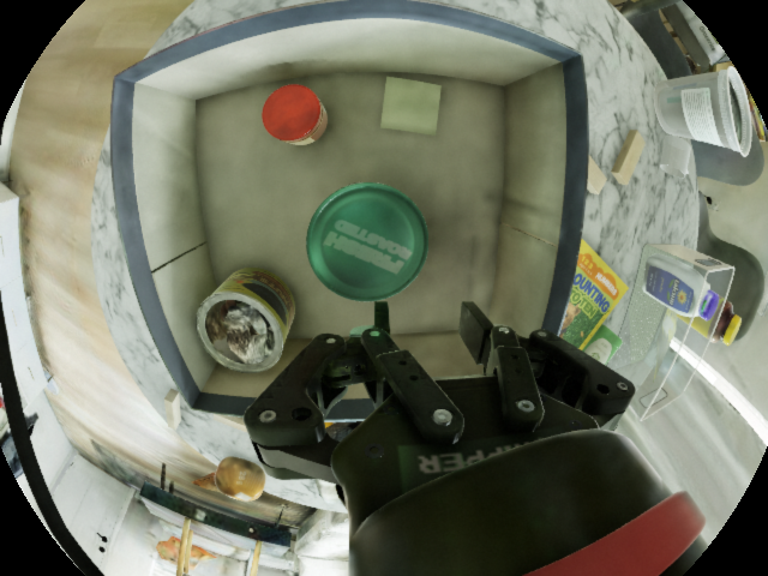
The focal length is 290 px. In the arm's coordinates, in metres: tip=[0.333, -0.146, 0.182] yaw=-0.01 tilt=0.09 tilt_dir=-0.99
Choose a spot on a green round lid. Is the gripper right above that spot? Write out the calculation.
Green round lid: at (346, 247)
Going straight down, the gripper lands at: (397, 256)
Gap right in the picture ≈ -0.047 m
Gap up in the picture ≈ 0.028 m
Picture right, in the arm's axes = (cos(yaw), sin(yaw)) = (cos(-0.01), sin(-0.01)) = (1.000, -0.010)
Picture up, in the arm's axes = (-sin(yaw), cos(yaw)) = (0.010, 1.000)
Move = gap right × picture right + gap up × picture up = -0.047 × (1.000, -0.010) + 0.028 × (0.010, 1.000) = (-0.047, 0.028) m
Goal = tip + move = (0.333, -0.146) + (-0.047, 0.028) = (0.286, -0.118) m
Length of the move = √((-0.047)² + 0.028²) = 0.055 m
Lined up (within 0.02 m)? 0.055 ≥ 0.02, so no
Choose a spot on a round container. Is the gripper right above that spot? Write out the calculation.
Round container: at (275, 309)
Going straight down, the gripper lands at: (397, 256)
Gap right in the picture ≈ -0.111 m
Gap up in the picture ≈ -0.030 m
Picture right, in the arm's axes = (cos(yaw), sin(yaw)) = (cos(-0.01), sin(-0.01)) = (1.000, -0.010)
Picture up, in the arm's axes = (-sin(yaw), cos(yaw)) = (0.010, 1.000)
Move = gap right × picture right + gap up × picture up = -0.111 × (1.000, -0.010) + (-0.030) × (0.010, 1.000) = (-0.111, -0.029) m
Goal = tip + move = (0.333, -0.146) + (-0.111, -0.029) = (0.222, -0.175) m
Length of the move = √((-0.111)² + (-0.029)²) = 0.115 m
Lined up (within 0.02 m)? 0.115 ≥ 0.02, so no
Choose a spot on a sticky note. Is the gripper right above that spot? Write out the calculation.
Sticky note: at (421, 101)
Going straight down, the gripper lands at: (397, 256)
Gap right in the picture ≈ 0.016 m
Gap up in the picture ≈ 0.149 m
Picture right, in the arm's axes = (cos(yaw), sin(yaw)) = (cos(-0.01), sin(-0.01)) = (1.000, -0.010)
Picture up, in the arm's axes = (-sin(yaw), cos(yaw)) = (0.010, 1.000)
Move = gap right × picture right + gap up × picture up = 0.016 × (1.000, -0.010) + 0.149 × (0.010, 1.000) = (0.017, 0.149) m
Goal = tip + move = (0.333, -0.146) + (0.017, 0.149) = (0.350, 0.003) m
Length of the move = √(0.017² + 0.149²) = 0.150 m
Lined up (within 0.02 m)? 0.150 ≥ 0.02, so no
